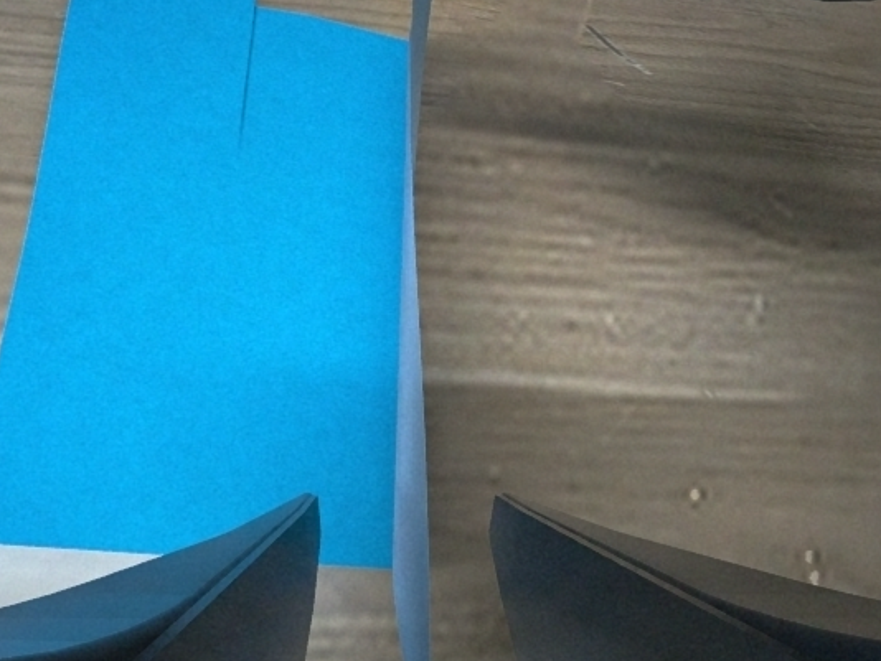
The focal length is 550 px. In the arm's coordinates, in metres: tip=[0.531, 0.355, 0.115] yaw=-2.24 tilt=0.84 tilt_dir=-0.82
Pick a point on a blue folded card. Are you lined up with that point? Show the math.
Blue folded card: at (238, 205)
Spot straight below the gripper: (347, 493)
Error right in the picture: about -0.044 m
Error up in the picture: about 0.106 m
Picture right, in the arm's axes = (cos(yaw), sin(yaw)) = (cos(-2.24), sin(-2.24)) = (-0.620, -0.784)
Picture up, in the arm's axes = (-sin(yaw), cos(yaw)) = (0.784, -0.620)
Move = error right * picture right + error up * picture up = -0.044 * (-0.620, -0.784) + 0.106 * (0.784, -0.620) = (0.110, -0.031) m
New position = tip + move = (0.531, 0.355) + (0.110, -0.031) = (0.641, 0.324) m
Distance to move = sqrt(0.110^2 + (-0.031)^2) = 0.114 m
Lined up (within 0.02 m)? 0.114 >= 0.02, so no
